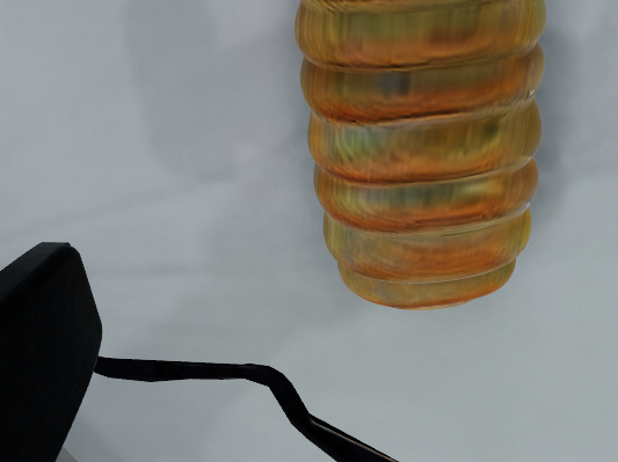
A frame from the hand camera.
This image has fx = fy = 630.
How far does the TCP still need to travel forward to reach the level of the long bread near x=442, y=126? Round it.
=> around 6 centimeters
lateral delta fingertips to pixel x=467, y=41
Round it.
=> 2 centimeters to the right
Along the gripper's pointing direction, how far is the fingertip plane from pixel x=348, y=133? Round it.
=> around 7 centimeters
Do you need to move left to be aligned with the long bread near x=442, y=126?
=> no
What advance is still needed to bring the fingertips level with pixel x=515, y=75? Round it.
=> around 7 centimeters
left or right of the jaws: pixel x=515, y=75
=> right
